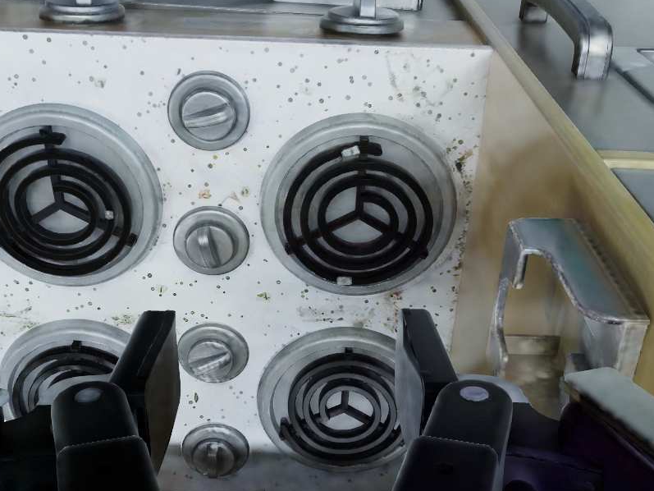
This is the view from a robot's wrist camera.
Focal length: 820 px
In this image, the depth of the oven knob @ (x=69, y=2) is roughly 21.1 inches.
In this image, the depth of the surface at (x=35, y=4) is roughly 23.2 inches.
In this image, the depth of the hob knob @ (x=208, y=246) is roughly 21.8 inches.
